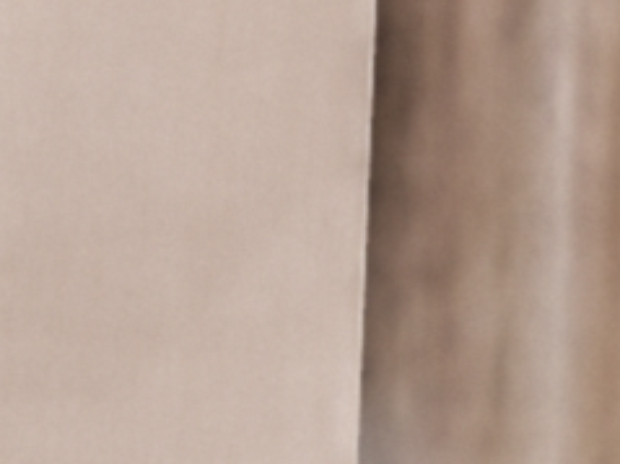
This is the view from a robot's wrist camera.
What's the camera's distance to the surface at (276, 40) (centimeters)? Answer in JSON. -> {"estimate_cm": 13.0}
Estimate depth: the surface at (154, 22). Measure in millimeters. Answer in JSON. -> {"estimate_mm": 131}
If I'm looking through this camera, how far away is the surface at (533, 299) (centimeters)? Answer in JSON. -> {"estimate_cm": 14.5}
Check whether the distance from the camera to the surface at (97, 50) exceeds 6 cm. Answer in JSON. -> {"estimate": true}
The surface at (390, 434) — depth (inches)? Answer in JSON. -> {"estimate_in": 5.6}
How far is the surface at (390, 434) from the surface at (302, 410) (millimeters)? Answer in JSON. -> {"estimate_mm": 18}
